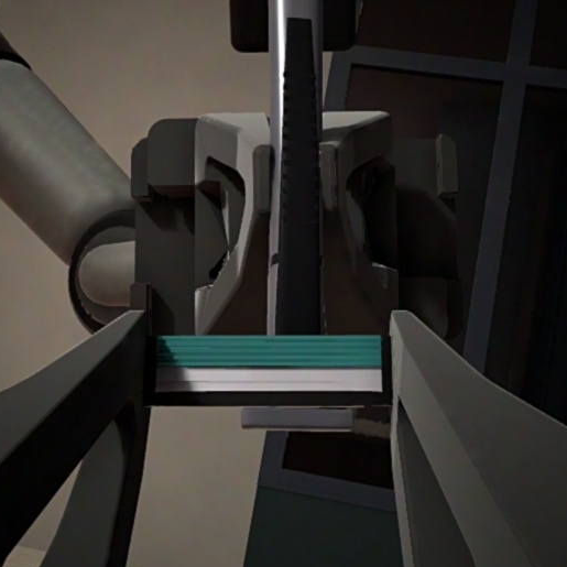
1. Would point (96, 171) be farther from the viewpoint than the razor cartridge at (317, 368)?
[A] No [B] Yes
B
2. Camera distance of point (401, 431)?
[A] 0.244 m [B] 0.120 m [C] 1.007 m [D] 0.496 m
B
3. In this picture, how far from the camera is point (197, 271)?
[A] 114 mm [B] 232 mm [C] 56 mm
B
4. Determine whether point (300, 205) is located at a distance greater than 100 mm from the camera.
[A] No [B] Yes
B
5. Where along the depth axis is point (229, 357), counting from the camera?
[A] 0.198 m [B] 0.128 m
B
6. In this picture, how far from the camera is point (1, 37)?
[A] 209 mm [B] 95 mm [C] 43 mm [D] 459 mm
D
